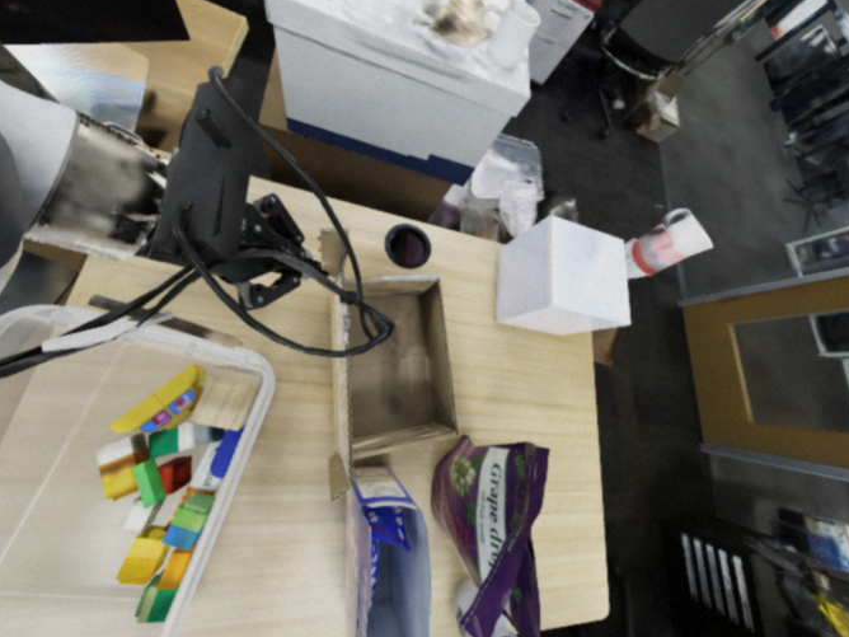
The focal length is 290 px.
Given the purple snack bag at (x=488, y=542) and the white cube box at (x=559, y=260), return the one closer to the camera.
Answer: the purple snack bag
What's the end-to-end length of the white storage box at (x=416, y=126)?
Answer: 0.481 meters
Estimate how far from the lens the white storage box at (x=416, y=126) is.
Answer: 0.692 meters
